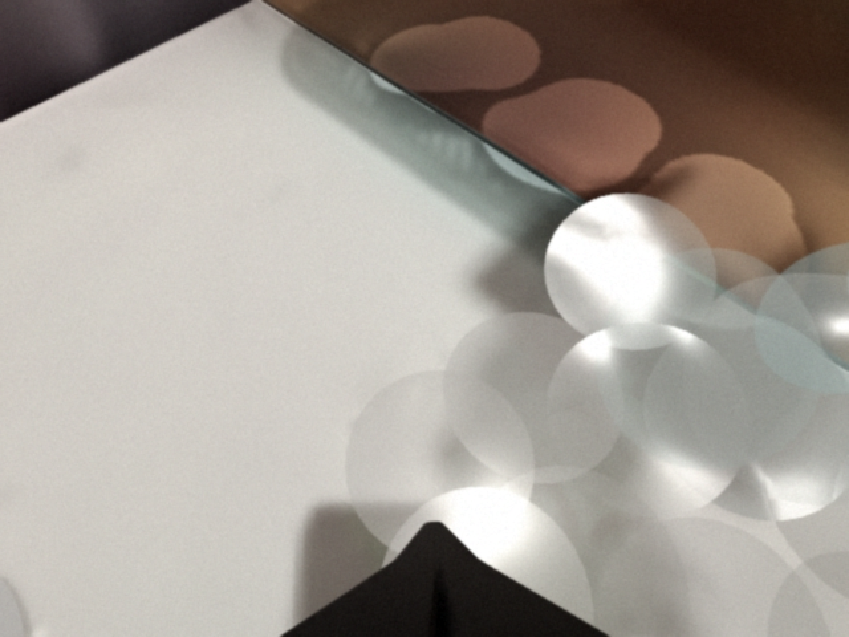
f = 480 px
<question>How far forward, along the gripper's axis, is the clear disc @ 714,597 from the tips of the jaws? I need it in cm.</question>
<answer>1.2</answer>
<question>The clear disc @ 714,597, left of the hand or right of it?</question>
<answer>right</answer>
